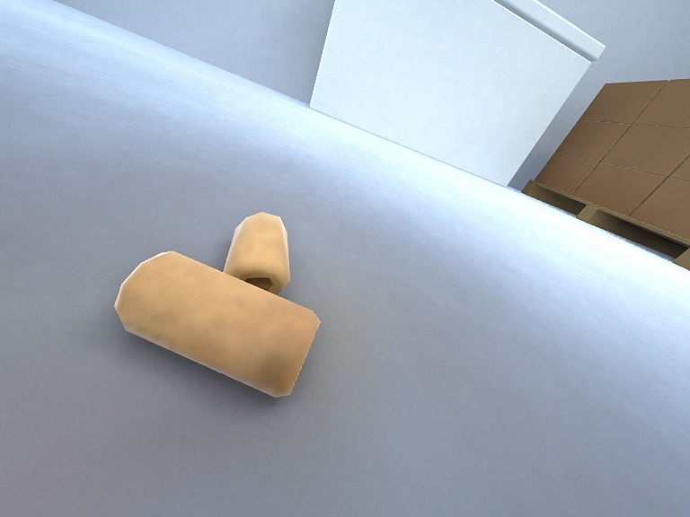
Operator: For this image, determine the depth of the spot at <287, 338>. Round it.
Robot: Roughly 2 inches.
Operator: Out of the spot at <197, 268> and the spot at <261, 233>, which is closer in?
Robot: The spot at <197, 268>.
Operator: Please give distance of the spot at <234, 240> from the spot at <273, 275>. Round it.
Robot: Roughly 1 inch.
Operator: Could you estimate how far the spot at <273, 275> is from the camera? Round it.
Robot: Roughly 3 inches.
